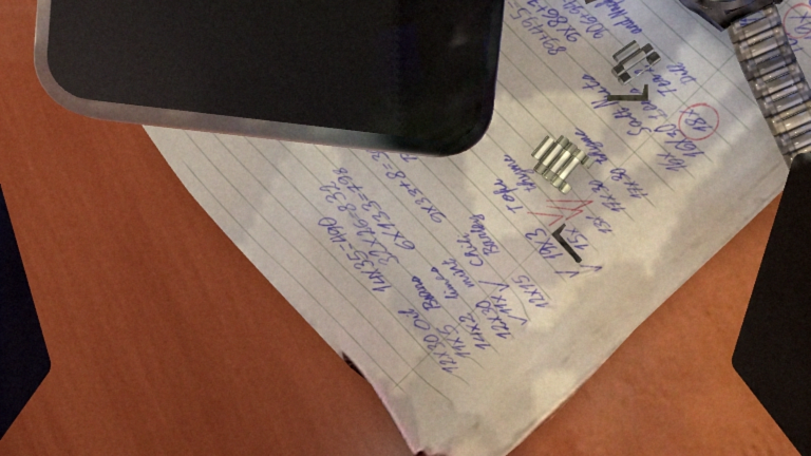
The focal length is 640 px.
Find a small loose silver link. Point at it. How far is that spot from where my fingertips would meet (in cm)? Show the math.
Where the fingertips would meet: at (400, 265), depth ≈ 6.8 cm
Small loose silver link: at (629, 57), depth ≈ 19.5 cm
Forward = object depth - fingertip depth = 19.5 - 6.8 = 12.7 cm
Right of the fingertips ≈ 6.9 cm
Down from the fingertips ≈ -5.6 cm
Straight-line distance = √(forward² + right² + down²) = √(12.7² + 6.9² + (-5.6)²) = 15.5 cm
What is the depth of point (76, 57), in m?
0.10
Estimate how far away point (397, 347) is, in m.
0.20
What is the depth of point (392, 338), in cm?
19.9
